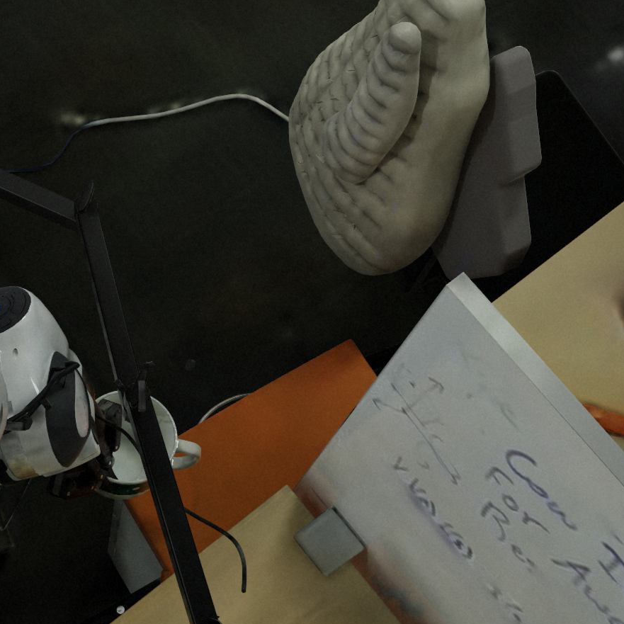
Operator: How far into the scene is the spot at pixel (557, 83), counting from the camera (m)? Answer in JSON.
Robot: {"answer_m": 2.08}
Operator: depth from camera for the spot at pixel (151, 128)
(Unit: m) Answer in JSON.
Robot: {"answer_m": 2.46}
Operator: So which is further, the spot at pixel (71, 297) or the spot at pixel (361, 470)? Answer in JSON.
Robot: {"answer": "spot at pixel (71, 297)"}
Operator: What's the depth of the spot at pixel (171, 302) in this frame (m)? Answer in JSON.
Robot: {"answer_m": 2.32}
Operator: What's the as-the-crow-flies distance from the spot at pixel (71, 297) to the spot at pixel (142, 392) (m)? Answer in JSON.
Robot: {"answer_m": 1.26}
